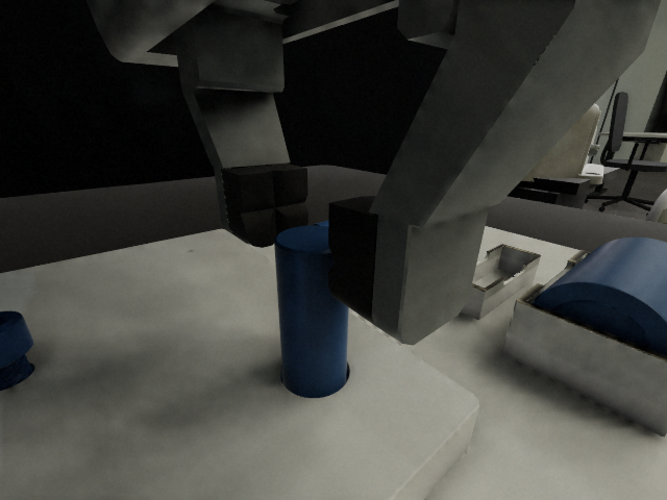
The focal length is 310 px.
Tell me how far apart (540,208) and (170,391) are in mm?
337

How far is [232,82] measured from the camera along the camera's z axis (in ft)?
0.230

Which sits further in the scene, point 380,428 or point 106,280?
point 106,280

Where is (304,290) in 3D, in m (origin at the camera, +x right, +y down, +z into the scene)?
(-0.006, 0.008, 0.060)

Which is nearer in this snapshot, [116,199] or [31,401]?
[31,401]

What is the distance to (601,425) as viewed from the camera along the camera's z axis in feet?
0.265

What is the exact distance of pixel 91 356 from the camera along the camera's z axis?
8.0 cm

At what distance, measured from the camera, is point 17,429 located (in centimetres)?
6.1

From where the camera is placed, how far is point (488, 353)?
0.105 meters

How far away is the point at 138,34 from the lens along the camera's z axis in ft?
0.246

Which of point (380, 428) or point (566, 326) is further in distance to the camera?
point (566, 326)

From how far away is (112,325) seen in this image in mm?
93

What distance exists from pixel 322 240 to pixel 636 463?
0.087 meters

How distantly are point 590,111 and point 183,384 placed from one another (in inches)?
19.30

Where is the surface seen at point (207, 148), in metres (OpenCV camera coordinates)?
(-0.030, -0.024, 0.075)

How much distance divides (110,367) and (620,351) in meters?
0.128

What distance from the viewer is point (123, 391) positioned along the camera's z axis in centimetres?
7.1
